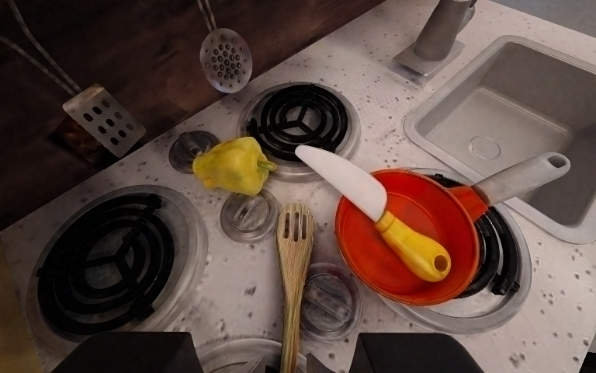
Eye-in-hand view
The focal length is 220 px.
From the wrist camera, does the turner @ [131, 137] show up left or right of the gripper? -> left
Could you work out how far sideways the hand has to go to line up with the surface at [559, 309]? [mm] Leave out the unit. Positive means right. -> +199
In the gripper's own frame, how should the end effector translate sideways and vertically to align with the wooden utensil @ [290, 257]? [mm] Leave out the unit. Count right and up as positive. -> [+2, +37]
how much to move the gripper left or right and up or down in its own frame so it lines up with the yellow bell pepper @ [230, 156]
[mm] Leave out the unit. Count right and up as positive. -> [-43, +115]
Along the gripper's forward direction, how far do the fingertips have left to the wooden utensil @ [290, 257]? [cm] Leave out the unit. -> 5.1
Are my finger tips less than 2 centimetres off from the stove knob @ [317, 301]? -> no
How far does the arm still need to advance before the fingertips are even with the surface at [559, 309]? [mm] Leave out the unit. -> 29
